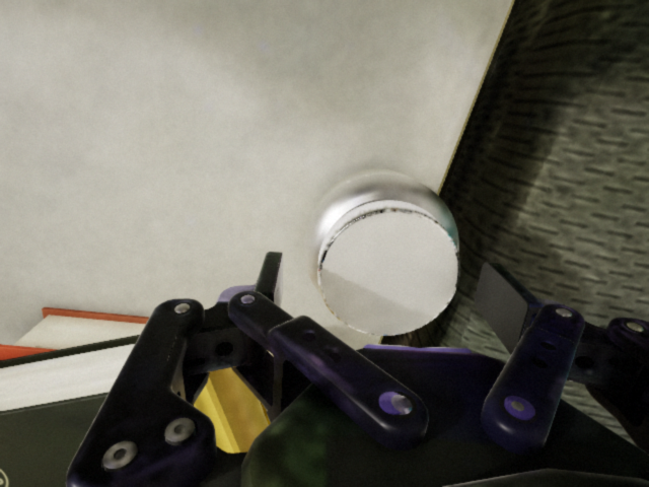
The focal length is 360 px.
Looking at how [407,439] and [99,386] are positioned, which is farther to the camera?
[99,386]

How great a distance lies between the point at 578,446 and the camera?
0.073 m

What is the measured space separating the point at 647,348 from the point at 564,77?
0.705 ft

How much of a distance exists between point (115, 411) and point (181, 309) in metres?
0.036

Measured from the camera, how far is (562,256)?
0.861ft

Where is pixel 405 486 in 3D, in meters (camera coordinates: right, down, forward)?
(0.014, 0.042, 0.063)

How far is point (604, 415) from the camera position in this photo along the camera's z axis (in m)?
0.322

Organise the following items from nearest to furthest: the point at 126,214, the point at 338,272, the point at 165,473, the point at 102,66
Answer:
the point at 165,473 < the point at 338,272 < the point at 102,66 < the point at 126,214

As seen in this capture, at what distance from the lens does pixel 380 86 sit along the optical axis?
191 millimetres

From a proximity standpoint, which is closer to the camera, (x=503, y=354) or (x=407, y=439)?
(x=407, y=439)

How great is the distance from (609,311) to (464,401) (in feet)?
0.847

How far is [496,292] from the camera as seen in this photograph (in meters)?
0.146

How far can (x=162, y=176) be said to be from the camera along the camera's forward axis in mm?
209

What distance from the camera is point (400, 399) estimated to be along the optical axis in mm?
72

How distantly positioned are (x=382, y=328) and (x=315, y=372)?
0.095 m

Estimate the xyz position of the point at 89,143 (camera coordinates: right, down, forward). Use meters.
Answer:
(-0.131, -0.056, 0.202)

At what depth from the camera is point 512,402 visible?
7.4 centimetres

